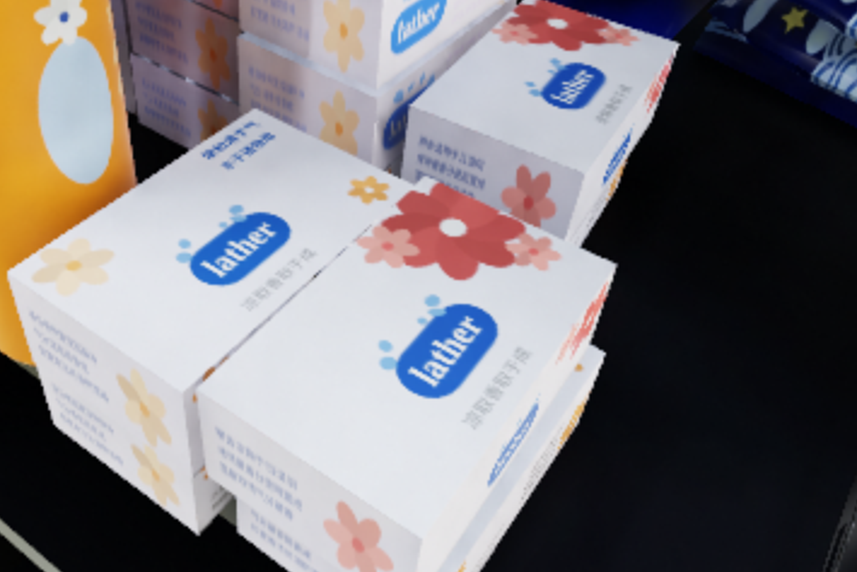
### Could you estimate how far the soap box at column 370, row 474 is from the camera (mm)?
180

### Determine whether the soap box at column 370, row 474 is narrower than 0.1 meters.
Yes.

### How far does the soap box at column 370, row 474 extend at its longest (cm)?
10.3

